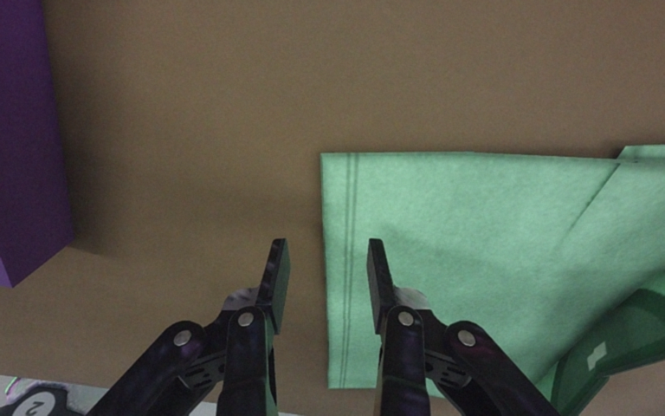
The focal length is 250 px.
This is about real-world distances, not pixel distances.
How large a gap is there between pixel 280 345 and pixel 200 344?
19.2cm

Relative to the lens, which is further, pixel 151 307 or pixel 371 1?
pixel 151 307

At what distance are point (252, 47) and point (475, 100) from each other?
0.104 metres

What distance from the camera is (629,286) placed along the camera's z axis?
173mm

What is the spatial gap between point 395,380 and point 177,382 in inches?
3.00

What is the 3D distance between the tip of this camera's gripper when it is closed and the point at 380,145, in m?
0.061

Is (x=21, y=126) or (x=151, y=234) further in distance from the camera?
(x=151, y=234)

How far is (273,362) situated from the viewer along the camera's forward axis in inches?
3.64

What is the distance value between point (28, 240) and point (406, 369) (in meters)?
0.192

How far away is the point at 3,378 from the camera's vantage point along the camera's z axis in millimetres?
683

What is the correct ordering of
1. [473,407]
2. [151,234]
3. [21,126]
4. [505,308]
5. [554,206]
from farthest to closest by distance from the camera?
[505,308], [151,234], [554,206], [21,126], [473,407]

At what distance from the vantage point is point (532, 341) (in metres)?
0.216

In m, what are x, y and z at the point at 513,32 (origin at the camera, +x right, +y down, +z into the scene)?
(0.074, -0.072, 0.102)

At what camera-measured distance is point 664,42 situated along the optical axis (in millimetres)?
104

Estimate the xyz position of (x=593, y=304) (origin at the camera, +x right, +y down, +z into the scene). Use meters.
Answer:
(0.196, 0.073, 0.186)

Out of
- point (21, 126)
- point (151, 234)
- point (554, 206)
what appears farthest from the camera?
point (151, 234)

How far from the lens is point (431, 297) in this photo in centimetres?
19.3

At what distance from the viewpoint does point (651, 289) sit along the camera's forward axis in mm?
164

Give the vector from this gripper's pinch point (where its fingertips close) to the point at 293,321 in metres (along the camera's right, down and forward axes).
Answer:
(-0.032, 0.080, 0.094)

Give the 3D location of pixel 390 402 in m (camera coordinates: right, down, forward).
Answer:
(0.014, 0.047, 0.060)

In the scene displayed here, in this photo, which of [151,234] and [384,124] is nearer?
[384,124]

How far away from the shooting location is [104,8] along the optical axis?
0.097 meters

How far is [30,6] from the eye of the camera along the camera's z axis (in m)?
0.092

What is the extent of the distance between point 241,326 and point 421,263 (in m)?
0.130

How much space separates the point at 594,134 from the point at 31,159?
10.80 inches

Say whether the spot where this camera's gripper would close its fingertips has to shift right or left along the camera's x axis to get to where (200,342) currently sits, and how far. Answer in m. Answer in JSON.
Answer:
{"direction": "left", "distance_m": 0.039}

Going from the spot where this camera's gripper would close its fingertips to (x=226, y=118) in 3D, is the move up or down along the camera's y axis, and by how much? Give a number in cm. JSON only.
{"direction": "up", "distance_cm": 6.6}
